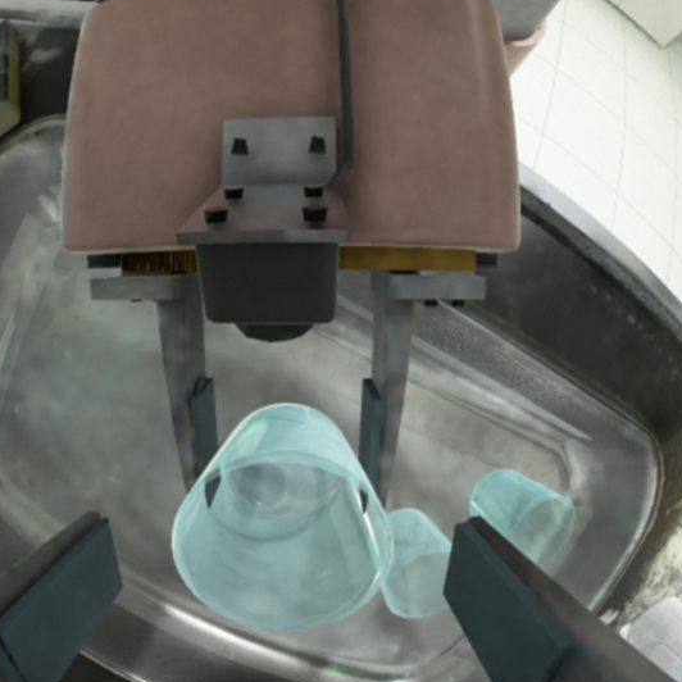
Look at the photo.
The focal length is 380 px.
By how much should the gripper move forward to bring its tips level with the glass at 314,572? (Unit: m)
Roughly 0.035 metres.
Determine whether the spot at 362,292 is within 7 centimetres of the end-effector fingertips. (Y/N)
N
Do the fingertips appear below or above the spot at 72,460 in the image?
In the image, the fingertips are below the spot at 72,460.
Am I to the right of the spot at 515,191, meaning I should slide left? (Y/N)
N
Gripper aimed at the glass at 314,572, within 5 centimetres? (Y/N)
Y
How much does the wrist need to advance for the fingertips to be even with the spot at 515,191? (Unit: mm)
Roughly 17 millimetres ahead of the tips.
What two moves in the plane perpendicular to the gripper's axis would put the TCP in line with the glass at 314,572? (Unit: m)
It's 0.009 metres to the right and 0.027 metres down in the gripper's frame.
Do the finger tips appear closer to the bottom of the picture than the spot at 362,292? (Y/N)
Y.
